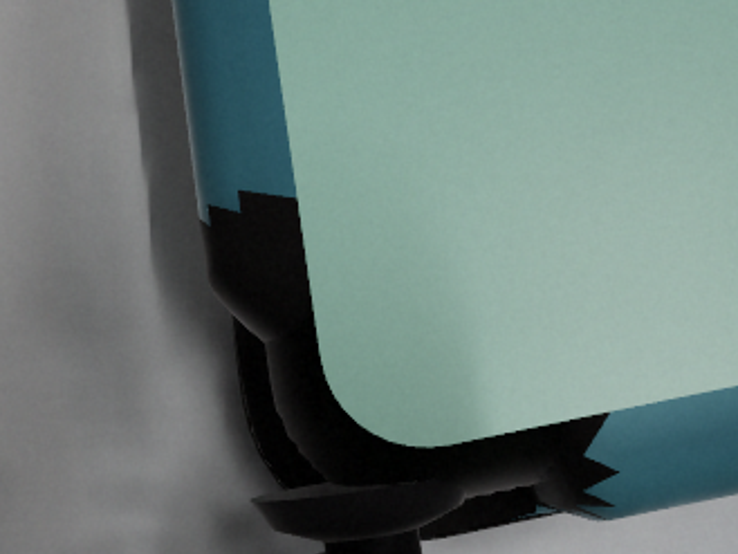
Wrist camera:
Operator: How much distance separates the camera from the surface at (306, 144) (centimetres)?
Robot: 18.9 cm
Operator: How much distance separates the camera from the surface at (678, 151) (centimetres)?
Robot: 18.8 cm
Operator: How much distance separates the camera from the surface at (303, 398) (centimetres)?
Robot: 18.9 cm
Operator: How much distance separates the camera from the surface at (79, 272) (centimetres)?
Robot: 27.4 cm
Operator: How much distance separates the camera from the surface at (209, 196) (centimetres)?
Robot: 19.4 cm
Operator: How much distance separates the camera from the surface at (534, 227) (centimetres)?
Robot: 18.5 cm
